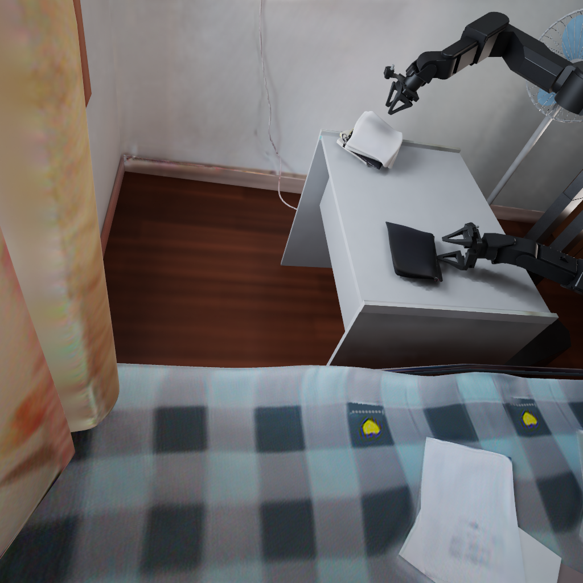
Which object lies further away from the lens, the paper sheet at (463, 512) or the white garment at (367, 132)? The white garment.
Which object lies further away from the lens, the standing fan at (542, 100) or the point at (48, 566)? The standing fan at (542, 100).
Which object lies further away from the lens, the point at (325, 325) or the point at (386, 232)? The point at (325, 325).
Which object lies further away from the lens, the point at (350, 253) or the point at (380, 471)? The point at (350, 253).
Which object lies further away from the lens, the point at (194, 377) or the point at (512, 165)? The point at (512, 165).
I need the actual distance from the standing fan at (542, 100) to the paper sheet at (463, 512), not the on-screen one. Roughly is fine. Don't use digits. One hundred seventy-seven centimetres.
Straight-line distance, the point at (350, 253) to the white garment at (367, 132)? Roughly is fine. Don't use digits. Fifty-three centimetres.
